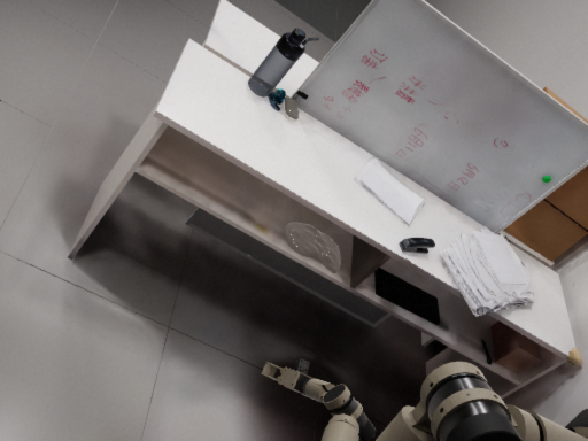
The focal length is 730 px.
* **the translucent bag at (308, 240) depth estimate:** 7.5 feet
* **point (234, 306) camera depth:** 8.6 feet
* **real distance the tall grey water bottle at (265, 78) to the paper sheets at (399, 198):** 1.9 feet
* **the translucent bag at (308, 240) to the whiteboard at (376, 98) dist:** 1.6 feet
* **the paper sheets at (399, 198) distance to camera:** 7.7 feet
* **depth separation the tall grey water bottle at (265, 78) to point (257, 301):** 1.8 feet
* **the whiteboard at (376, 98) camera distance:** 7.4 feet
